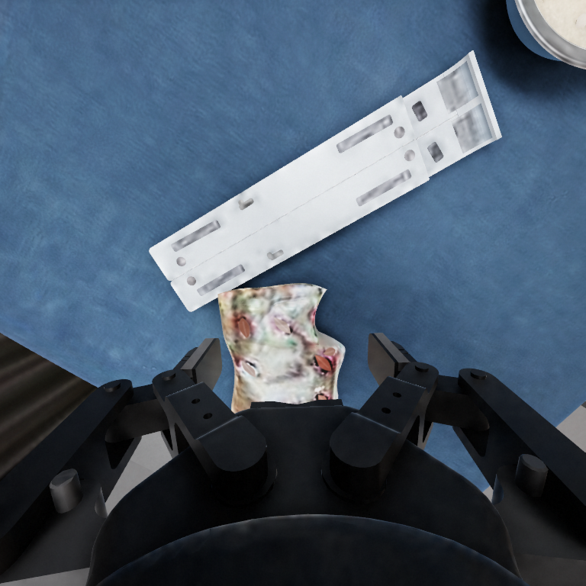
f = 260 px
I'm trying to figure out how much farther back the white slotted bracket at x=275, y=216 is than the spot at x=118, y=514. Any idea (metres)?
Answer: 0.139 m
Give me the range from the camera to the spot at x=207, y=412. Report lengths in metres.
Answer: 0.073 m
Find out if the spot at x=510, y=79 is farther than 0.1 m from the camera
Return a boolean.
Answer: true
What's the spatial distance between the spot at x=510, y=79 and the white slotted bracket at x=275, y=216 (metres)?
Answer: 0.196 m
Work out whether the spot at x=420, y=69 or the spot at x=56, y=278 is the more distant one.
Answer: the spot at x=56, y=278
